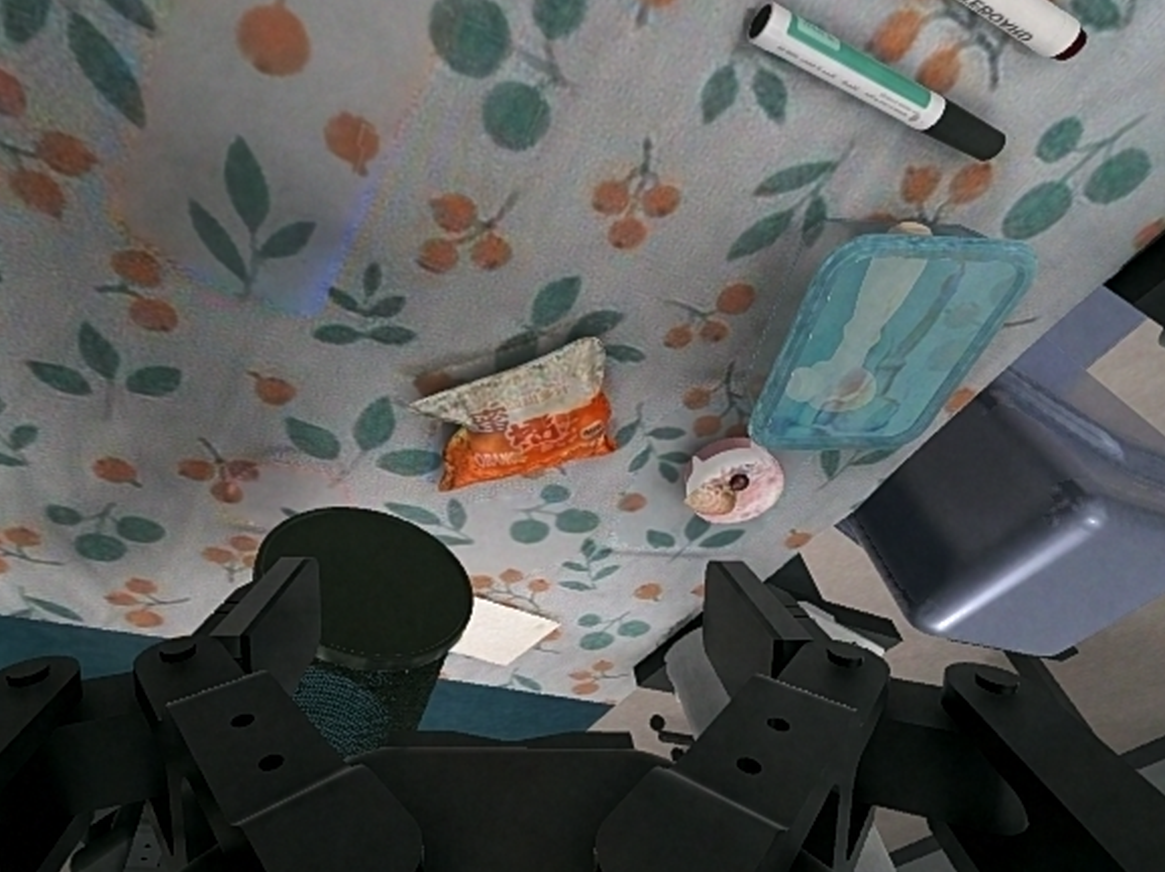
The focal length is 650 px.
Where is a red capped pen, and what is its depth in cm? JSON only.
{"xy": [998, 7], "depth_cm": 27.6}
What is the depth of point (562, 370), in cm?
38.4
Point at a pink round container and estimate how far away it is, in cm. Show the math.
Position in the image: (711, 477)
Opposite edges: (684, 480), (783, 480)
Size in the image = 783 − 684 = 99 px
Physical size ≈ 6.6 cm
Depth = focal length × physical size ÷ size in the image = 650 × 6.6 ÷ 99 = 43.3 cm
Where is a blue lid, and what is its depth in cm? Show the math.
Position in the image: (846, 350)
Opposite edges: (799, 449), (954, 236)
Size in the image = √((954 − 799)² + (449 − 236)²) = 263 px
Physical size ≈ 14.2 cm
Depth = focal length × physical size ÷ size in the image = 650 × 14.2 ÷ 263 = 35.1 cm
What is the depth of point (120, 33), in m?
0.270
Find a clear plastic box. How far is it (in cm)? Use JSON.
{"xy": [778, 325], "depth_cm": 37.4}
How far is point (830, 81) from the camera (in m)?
0.293
